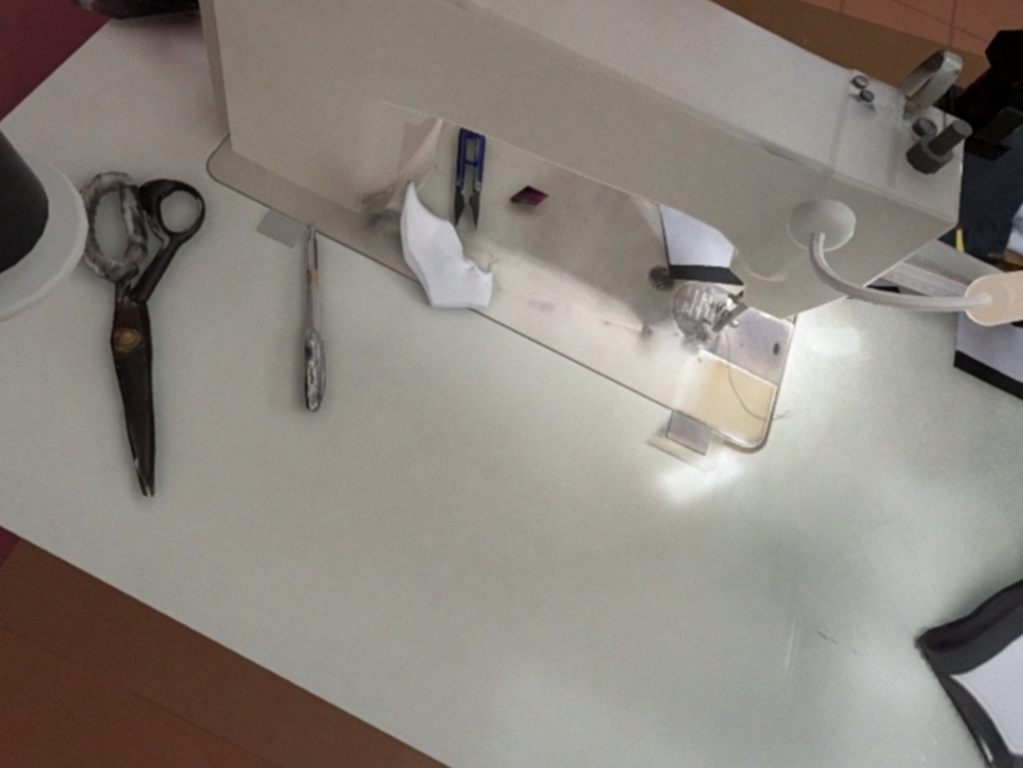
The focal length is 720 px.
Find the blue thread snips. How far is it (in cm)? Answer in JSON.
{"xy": [460, 159], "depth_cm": 59.7}
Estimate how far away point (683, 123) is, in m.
0.37
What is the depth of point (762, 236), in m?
0.41
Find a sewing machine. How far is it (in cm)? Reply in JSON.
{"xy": [695, 111], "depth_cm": 36.9}
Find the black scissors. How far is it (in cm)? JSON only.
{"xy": [129, 347], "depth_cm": 47.2}
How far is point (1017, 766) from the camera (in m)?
0.46
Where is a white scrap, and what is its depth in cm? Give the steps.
Position in the image: (463, 289)
Opposite edges: (401, 217), (478, 308)
Apparent size = sqrt((478 - 401)^2 + (308 - 217)^2) = 119 px
Physical size ≈ 9.1 cm
Depth = focal length * physical size / apparent size = 720 * 9.1 / 119 = 55.1 cm
